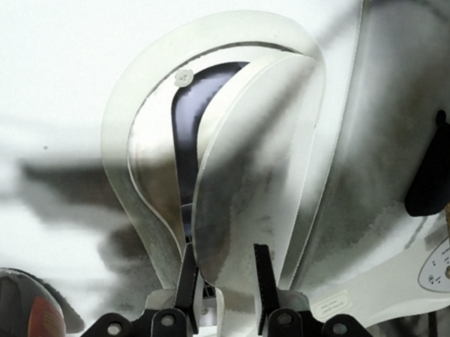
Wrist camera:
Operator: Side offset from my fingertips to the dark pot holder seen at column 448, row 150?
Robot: right: 280 mm
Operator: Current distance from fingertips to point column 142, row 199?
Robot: 66 mm
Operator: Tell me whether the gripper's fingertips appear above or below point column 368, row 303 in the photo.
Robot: above
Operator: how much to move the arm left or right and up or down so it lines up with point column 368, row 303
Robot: right: 238 mm, then down: 290 mm
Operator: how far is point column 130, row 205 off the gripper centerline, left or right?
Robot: left: 61 mm
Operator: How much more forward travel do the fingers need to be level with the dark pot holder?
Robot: 165 mm
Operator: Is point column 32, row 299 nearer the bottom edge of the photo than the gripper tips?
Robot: yes
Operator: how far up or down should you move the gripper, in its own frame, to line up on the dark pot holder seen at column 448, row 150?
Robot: down: 10 mm
